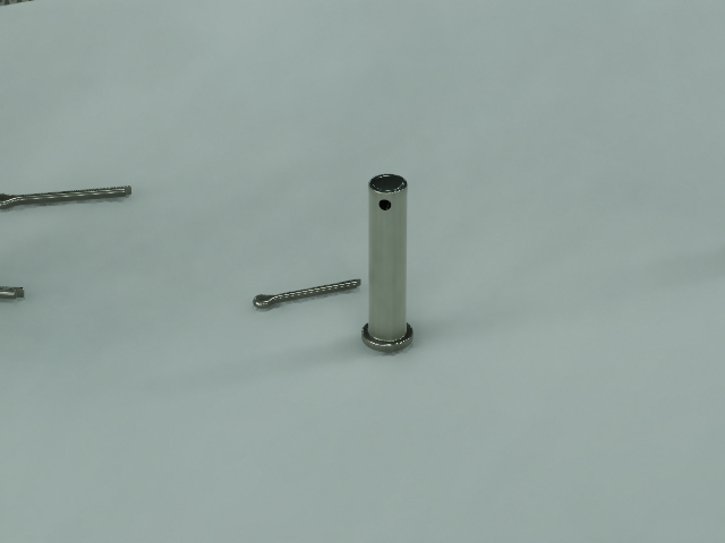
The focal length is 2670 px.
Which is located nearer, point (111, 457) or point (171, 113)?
point (111, 457)

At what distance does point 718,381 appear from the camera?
3.042 feet

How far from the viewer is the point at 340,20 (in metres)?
1.163

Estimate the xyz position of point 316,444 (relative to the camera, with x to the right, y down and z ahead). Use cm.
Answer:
(-1.5, 5.8, 89.6)

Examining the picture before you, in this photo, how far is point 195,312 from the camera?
96.5 cm

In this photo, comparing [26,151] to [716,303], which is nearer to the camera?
[716,303]

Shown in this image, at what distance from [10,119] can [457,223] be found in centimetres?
19.8

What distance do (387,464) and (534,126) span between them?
0.239 metres

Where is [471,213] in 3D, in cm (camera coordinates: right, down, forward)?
(4.2, -2.2, 102.4)

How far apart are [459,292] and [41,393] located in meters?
0.160

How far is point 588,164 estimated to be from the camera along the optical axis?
1056 mm

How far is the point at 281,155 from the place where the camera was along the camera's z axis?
1062 millimetres

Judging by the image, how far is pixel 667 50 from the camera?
44.82 inches

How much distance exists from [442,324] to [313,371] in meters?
0.055

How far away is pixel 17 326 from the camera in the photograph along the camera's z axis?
95.8 cm

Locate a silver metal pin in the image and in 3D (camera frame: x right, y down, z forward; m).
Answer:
[383,325], at (0.007, 0.019, 0.938)

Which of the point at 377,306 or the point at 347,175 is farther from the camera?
the point at 347,175

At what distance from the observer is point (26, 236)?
1010mm
